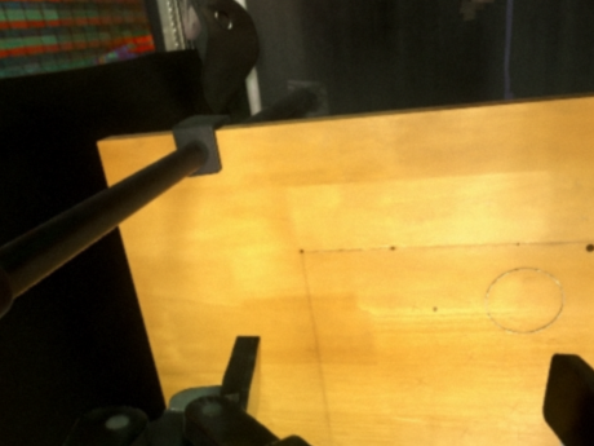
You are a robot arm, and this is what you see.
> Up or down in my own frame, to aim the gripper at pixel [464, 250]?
Down.
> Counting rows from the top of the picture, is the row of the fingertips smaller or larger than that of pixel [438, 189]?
Larger.
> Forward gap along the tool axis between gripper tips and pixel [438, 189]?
Roughly 387mm.
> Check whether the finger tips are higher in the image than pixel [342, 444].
Yes.
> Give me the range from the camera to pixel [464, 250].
Roughly 564mm.
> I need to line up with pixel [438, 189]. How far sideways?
105mm right.
